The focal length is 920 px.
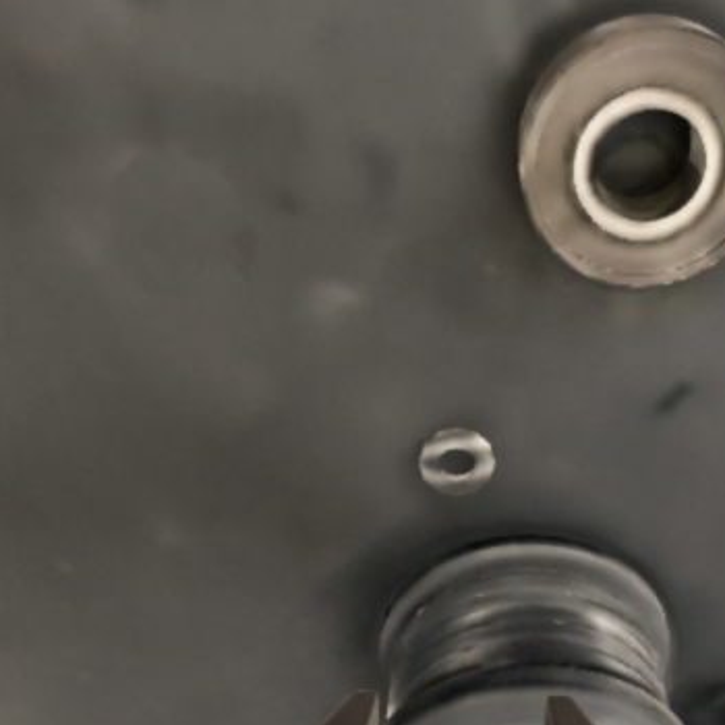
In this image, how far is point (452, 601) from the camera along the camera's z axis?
0.532ft

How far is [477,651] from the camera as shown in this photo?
0.479 feet

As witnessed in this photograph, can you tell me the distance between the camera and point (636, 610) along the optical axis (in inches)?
6.47

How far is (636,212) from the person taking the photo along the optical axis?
129mm

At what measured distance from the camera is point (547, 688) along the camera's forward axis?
134 millimetres

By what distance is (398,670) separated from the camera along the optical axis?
0.532ft

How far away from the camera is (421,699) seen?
0.460 feet

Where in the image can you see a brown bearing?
(620, 233)

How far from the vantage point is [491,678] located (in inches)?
5.33

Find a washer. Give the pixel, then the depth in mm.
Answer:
(483, 462), 156 mm

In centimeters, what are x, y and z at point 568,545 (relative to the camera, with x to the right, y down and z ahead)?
(3.8, 3.4, 16.3)

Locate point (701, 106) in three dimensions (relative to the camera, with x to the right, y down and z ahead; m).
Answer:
(0.044, -0.033, 0.117)
